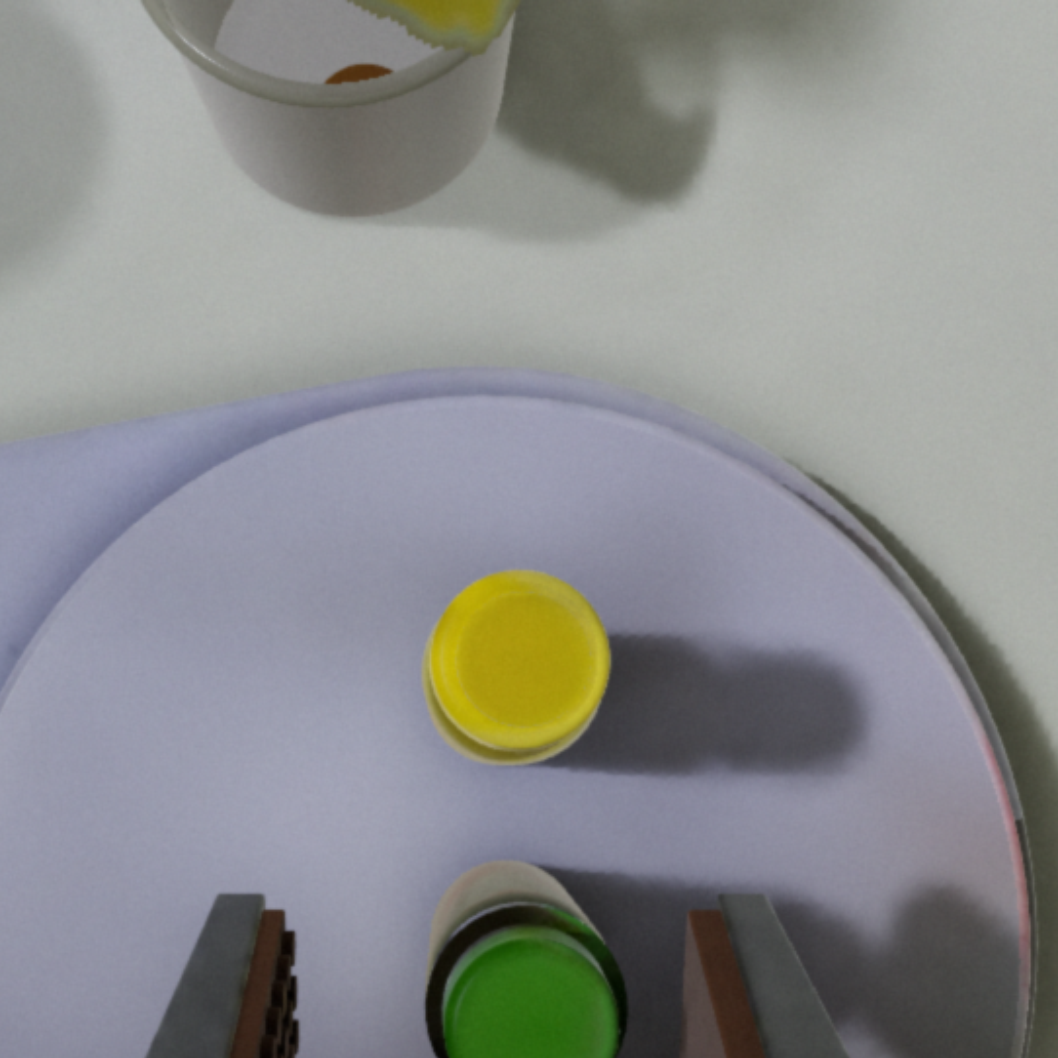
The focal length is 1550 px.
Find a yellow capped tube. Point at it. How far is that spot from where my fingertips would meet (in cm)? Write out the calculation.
Where the fingertips would meet: at (491, 997), depth ≈ 14.8 cm
Yellow capped tube: at (526, 651), depth ≈ 13.7 cm
Forward = object depth - fingertip depth = 13.7 - 14.8 = -1.1 cm
Right of the fingertips ≈ 0.3 cm
Down from the fingertips ≈ -3.4 cm
Total distance = √(forward² + right² + down²) = √((-1.1)² + 0.3² + (-3.4)²) = 3.6 cm
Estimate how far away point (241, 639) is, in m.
0.21
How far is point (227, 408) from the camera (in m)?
0.23
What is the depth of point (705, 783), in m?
0.20
